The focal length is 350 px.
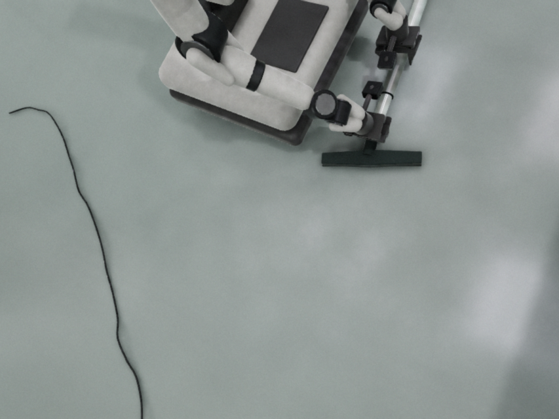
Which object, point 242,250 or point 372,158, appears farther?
point 242,250

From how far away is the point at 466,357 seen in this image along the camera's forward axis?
82.0 cm

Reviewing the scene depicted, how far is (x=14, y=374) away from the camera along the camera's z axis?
1204mm

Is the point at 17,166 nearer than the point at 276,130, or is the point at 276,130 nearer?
the point at 276,130

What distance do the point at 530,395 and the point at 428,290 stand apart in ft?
0.99

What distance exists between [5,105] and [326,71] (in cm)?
141.7

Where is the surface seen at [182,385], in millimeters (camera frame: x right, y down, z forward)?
(-281, 512, 1017)

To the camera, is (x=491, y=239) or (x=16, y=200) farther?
(x=16, y=200)

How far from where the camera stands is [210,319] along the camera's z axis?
1034 millimetres

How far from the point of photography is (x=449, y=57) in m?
0.99

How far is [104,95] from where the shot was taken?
1362 millimetres

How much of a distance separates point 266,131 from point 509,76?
0.68m

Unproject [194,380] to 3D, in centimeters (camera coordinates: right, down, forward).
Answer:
(-24.5, 49.4, 101.0)

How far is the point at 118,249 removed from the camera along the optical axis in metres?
1.19

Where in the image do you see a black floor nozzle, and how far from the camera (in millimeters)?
(390, 158), 944 millimeters

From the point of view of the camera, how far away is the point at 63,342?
1173 mm

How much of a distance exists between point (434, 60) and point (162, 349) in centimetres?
117.5

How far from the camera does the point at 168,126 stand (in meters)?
1.24
